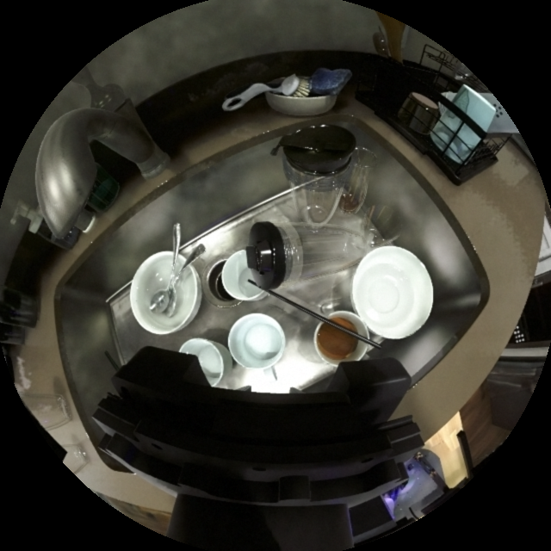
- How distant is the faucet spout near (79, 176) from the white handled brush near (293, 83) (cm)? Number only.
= 33.8
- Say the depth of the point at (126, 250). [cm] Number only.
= 32.7
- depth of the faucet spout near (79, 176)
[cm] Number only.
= 5.6
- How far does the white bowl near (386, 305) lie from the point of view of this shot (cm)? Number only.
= 32.3
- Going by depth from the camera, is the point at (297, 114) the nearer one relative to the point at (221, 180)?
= Yes
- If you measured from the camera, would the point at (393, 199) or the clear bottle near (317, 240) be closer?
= clear bottle near (317, 240)
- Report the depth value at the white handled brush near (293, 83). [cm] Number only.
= 21.3
